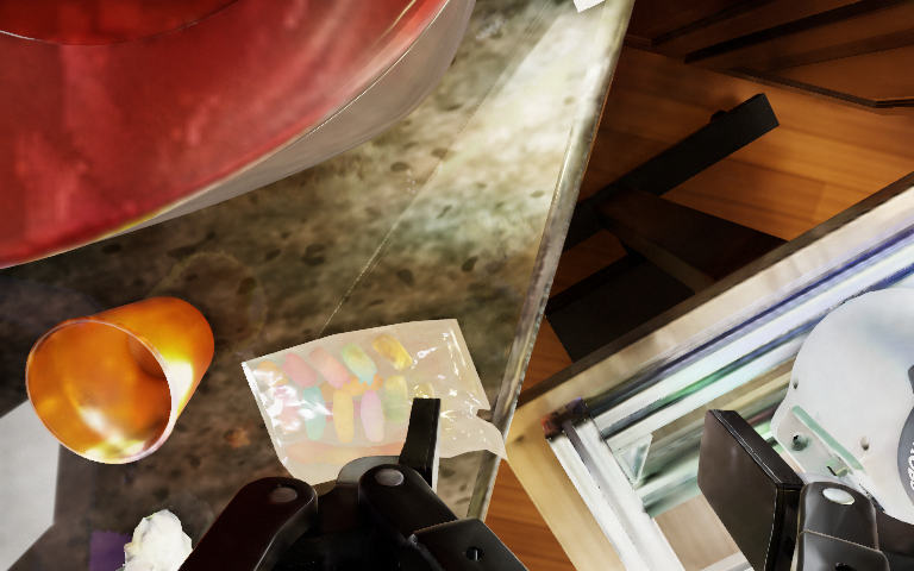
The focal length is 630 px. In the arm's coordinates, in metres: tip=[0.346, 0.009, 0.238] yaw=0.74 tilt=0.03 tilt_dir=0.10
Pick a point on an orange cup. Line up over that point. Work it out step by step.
Orange cup: pixel (118, 409)
Spot straight below the gripper: (499, 250)
Gap right in the picture ≈ -0.224 m
Gap up in the picture ≈ -0.093 m
Picture right, in the arm's axes = (cos(yaw), sin(yaw)) = (cos(0.74), sin(0.74)) = (0.738, 0.674)
Picture up, in the arm's axes = (-sin(yaw), cos(yaw)) = (-0.674, 0.738)
Move = gap right * picture right + gap up * picture up = -0.224 * (0.738, 0.674) + (-0.093) * (-0.674, 0.738) = (-0.103, -0.220) m
Target = tip + move = (0.346, 0.009) + (-0.103, -0.220) = (0.243, -0.211) m
Distance to move = sqrt((-0.103)^2 + (-0.220)^2) = 0.243 m
Lined up before the move (within 0.02 m)? 0.243 >= 0.02, so no
